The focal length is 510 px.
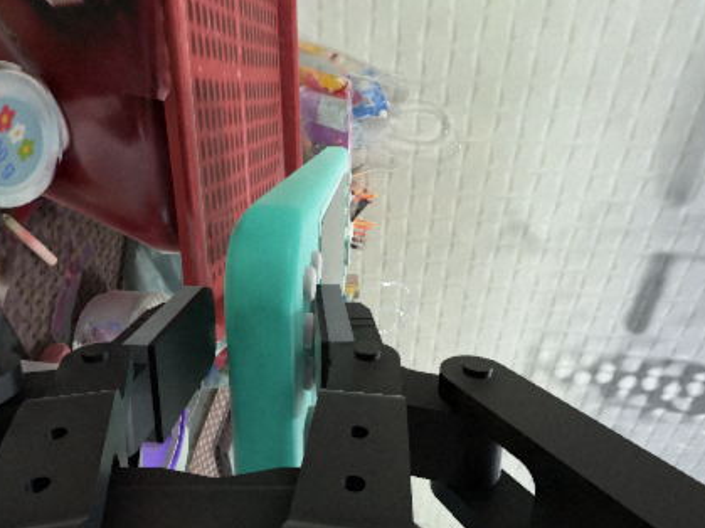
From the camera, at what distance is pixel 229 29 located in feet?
0.965

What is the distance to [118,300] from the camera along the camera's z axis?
0.346 metres

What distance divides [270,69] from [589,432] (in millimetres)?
367

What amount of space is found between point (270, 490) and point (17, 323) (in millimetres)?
295

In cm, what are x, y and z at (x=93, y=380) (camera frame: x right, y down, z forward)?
(-4.3, 1.9, 8.0)

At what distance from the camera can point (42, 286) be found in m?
0.307

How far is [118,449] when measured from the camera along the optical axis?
6.8 centimetres

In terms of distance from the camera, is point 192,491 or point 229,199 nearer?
point 192,491

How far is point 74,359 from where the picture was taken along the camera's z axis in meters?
0.086

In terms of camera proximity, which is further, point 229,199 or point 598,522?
point 229,199

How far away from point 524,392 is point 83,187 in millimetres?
228

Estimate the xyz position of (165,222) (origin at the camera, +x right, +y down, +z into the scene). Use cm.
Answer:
(-9.7, -2.1, 25.5)

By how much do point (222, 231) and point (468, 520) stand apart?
9.38 inches

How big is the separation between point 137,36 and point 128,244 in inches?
9.06

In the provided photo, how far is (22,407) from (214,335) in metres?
0.070

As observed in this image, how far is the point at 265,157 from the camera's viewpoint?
0.380 meters

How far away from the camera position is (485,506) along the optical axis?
0.087 metres

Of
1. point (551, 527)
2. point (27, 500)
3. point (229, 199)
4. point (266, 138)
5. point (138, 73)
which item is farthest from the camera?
point (266, 138)

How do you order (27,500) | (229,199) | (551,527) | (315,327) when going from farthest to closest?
(229,199), (315,327), (551,527), (27,500)

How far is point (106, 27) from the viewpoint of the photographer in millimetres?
210

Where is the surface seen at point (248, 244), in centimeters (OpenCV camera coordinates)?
(-2.1, -0.4, 9.9)

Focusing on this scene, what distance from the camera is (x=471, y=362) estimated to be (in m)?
0.090
